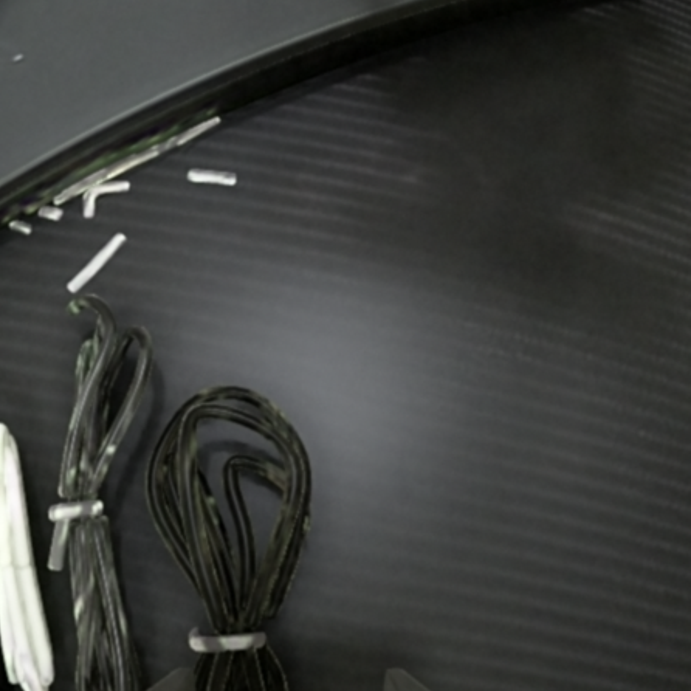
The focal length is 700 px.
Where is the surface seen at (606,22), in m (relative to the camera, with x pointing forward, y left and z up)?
(0.220, -0.091, 0.118)

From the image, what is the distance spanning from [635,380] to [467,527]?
0.06 metres

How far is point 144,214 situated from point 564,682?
16.9 centimetres

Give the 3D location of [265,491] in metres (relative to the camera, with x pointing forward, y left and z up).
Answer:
(0.168, 0.020, -0.036)

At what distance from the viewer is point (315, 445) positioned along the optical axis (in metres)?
0.17

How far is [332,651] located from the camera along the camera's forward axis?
15.7cm

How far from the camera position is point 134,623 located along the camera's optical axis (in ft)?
0.51

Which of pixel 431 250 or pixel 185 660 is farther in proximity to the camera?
pixel 431 250

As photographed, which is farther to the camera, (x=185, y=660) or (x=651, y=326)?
(x=651, y=326)

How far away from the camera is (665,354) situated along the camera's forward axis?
18.5cm

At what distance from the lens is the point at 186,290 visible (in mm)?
182

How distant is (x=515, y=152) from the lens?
200 millimetres

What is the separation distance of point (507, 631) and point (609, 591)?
0.03 meters

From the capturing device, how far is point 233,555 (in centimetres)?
15.6

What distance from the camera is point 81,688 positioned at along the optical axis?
131 mm

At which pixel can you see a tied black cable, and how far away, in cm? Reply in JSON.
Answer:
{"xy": [90, 533], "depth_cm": 14.4}

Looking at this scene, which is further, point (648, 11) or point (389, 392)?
point (648, 11)
